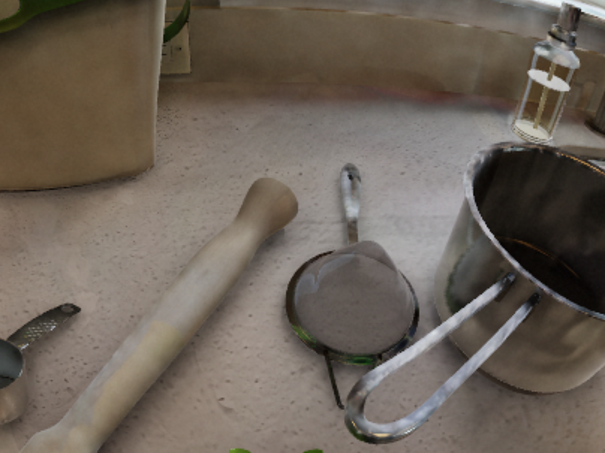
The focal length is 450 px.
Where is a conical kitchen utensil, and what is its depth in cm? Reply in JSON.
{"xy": [348, 313], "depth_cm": 27.5}
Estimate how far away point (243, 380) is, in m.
0.275
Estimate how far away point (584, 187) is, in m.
0.307
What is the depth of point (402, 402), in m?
0.267
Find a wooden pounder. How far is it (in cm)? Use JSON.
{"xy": [264, 202], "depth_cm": 34.2}
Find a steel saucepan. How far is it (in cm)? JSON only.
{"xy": [574, 229], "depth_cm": 33.1}
